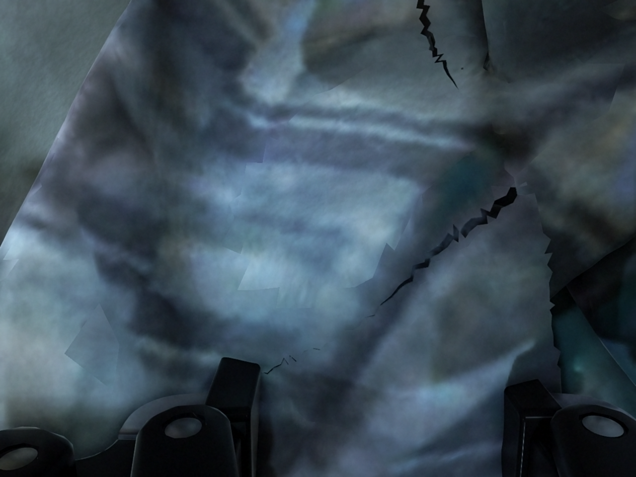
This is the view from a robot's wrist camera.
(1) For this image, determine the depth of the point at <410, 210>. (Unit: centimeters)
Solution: Close to 8.3 centimeters.
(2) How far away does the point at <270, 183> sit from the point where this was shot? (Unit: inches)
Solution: That's 3.9 inches.
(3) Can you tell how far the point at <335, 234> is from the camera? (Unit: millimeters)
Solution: About 87 millimeters from the camera.
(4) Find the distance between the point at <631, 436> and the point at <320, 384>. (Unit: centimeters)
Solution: That's roughly 4.2 centimeters.
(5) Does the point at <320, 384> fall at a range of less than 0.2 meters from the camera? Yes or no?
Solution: Yes.
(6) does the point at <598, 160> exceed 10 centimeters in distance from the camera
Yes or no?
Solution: No.
